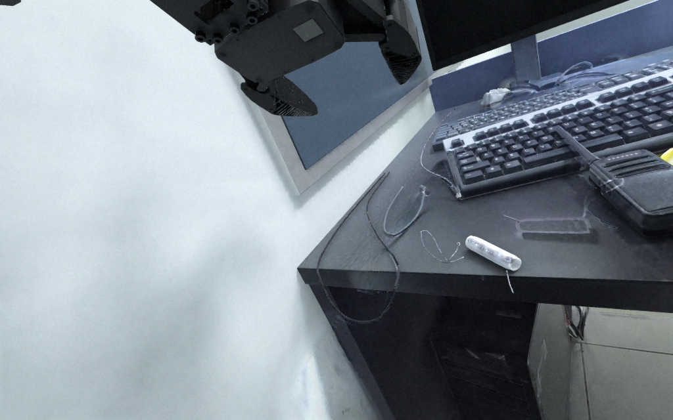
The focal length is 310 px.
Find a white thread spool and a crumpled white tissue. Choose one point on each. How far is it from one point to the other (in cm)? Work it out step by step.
White thread spool: pixel (484, 246), depth ≈ 30.8 cm
Crumpled white tissue: pixel (489, 101), depth ≈ 81.5 cm
Offset in the image plane ≈ 41.7 cm
Depth offset = 81.5 - 30.8 = 50.7 cm
Straight-line distance = √(offset in the image plane² + depth offset²) = √(41.7² + 50.7²) = 65.6 cm
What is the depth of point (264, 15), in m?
0.176
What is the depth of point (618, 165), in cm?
31.0
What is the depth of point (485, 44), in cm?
79.9
